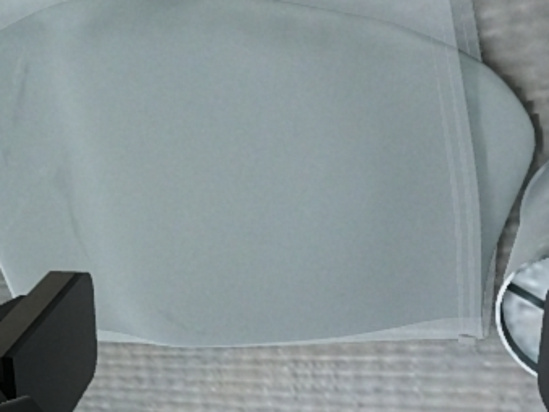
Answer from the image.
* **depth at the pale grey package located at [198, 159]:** 32cm
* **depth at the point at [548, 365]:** 14cm
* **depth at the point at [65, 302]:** 13cm
